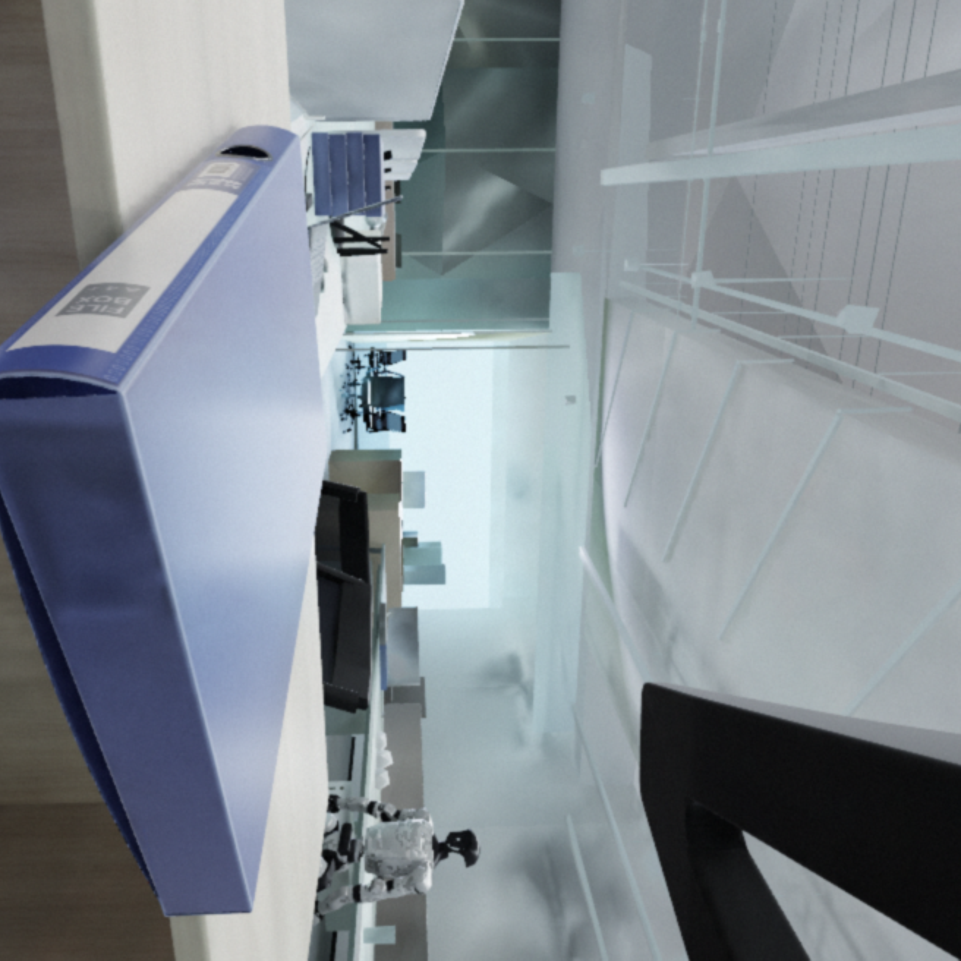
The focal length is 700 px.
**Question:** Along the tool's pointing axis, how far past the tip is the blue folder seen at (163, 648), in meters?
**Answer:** Approximately 0.111 meters.

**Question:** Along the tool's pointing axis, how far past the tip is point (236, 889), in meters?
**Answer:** Approximately 0.170 meters.

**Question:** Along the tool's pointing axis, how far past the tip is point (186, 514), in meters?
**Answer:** Approximately 0.116 meters.

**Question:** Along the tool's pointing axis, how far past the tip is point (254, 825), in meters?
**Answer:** Approximately 0.184 meters.

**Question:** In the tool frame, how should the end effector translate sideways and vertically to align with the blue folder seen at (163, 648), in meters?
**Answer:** The in-plane displacement from the gripper axis to the blue folder seen at (163, 648) amounts to 0.055 meters to the left and 0.038 meters down.

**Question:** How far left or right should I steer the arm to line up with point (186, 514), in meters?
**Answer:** Just about 0.050 meters to the left.

